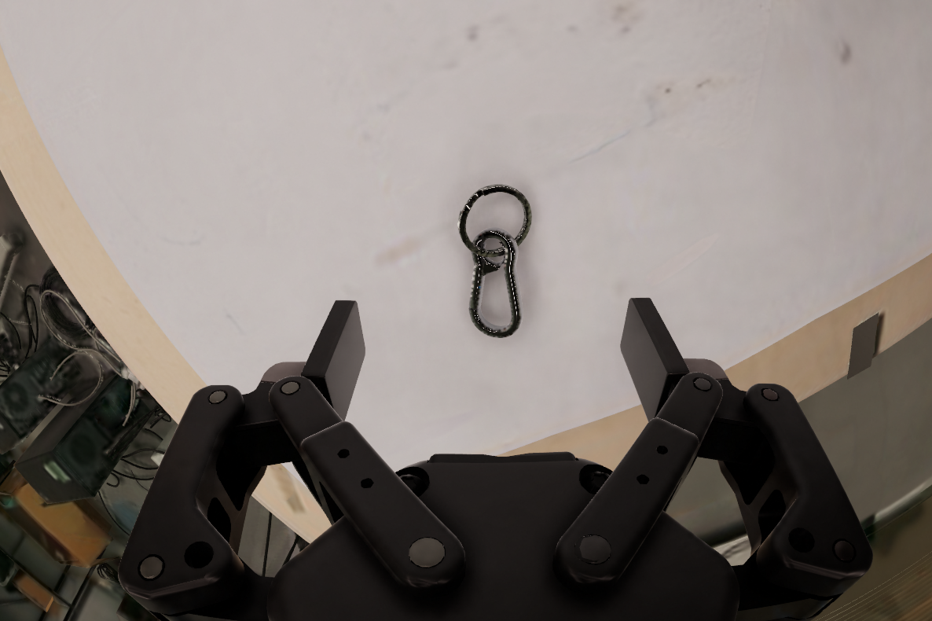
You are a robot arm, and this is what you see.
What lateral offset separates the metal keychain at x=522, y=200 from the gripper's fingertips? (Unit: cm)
right 1.2

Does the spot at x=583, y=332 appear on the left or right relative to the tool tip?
right

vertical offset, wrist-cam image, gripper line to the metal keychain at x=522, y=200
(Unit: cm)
up 2.7

